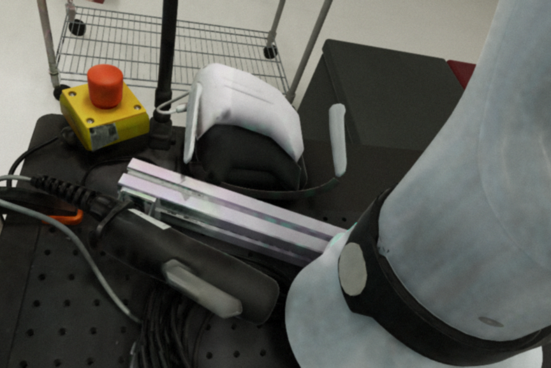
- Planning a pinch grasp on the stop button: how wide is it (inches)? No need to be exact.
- 4 inches
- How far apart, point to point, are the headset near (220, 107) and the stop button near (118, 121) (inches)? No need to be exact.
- 5 inches
